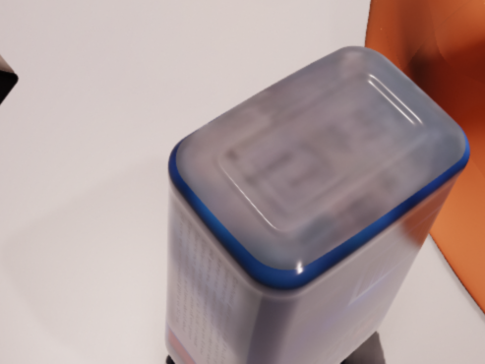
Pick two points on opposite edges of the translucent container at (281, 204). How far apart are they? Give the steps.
Real span ≈ 5.8 cm
Opposite edges: (168, 203), (441, 208)
Span in the image = √((441 - 168)² + (208 - 203)²) = 273 px
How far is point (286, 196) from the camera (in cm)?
15.8
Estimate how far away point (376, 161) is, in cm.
16.6
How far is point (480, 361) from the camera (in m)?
0.250
